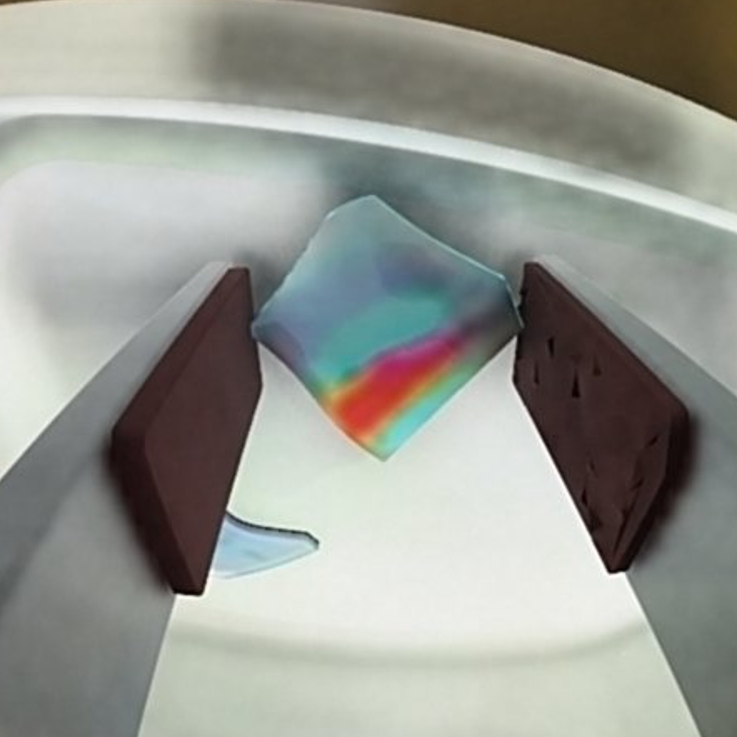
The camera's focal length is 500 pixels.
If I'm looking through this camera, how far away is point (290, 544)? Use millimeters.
120 millimetres
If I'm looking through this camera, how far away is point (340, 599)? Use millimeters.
137 millimetres
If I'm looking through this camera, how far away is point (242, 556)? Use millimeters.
123 millimetres
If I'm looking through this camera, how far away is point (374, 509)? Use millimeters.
118 millimetres
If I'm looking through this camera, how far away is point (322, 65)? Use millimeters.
22 millimetres
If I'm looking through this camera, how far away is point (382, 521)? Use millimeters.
120 millimetres
